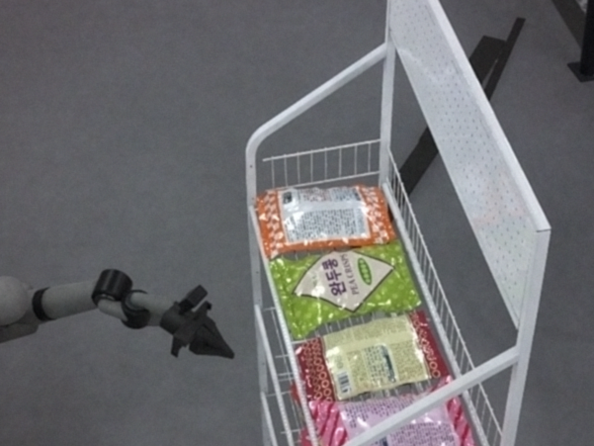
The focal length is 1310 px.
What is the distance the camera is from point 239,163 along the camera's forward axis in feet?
12.307

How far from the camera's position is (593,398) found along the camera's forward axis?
10.194 feet

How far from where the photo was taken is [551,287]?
11.056ft

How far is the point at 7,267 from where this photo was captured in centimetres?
347.3

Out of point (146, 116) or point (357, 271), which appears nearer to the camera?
point (357, 271)

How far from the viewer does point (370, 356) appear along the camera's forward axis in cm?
203.4

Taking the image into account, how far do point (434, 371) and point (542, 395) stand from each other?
3.805 ft

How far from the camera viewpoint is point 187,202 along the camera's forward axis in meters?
3.639

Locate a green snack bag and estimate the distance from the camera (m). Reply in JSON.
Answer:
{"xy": [364, 288], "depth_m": 2.152}

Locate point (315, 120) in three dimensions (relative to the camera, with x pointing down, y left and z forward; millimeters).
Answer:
(-304, -56, 3884)

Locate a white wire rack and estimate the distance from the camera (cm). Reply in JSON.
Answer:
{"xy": [499, 146], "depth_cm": 165.3}

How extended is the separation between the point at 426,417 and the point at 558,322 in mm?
1432

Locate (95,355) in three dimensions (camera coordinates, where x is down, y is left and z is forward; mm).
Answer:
(328, 499, 3243)

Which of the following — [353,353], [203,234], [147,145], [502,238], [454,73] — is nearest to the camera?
[502,238]

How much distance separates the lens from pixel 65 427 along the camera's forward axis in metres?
3.084

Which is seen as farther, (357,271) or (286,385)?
(286,385)

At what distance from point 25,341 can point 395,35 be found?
1.560 m

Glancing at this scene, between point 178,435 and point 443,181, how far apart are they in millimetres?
1106

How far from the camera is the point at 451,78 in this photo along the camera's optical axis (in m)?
1.824
